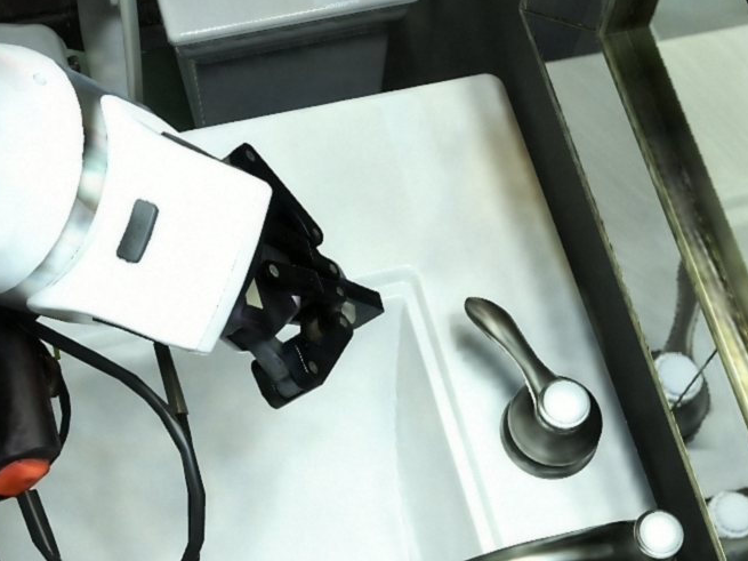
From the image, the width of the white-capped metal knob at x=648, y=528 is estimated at twenty-eight millimetres.
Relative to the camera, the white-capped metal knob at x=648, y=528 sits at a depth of six hundred forty-six millimetres.
